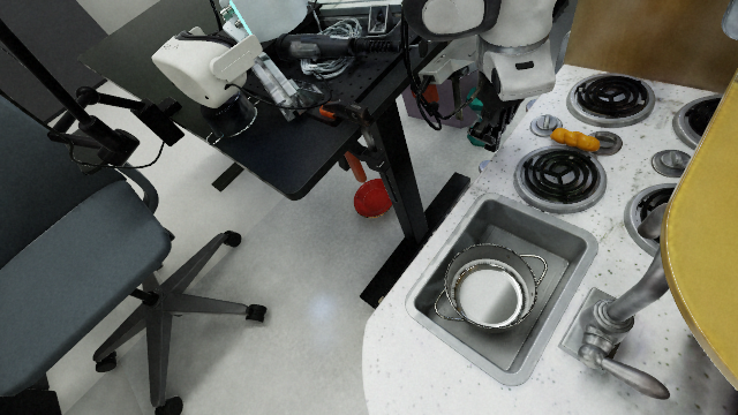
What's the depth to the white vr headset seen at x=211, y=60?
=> 49.3 cm
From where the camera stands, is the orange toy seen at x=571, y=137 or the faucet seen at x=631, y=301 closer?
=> the faucet
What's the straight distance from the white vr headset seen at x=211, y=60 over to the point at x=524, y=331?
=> 62.4 cm
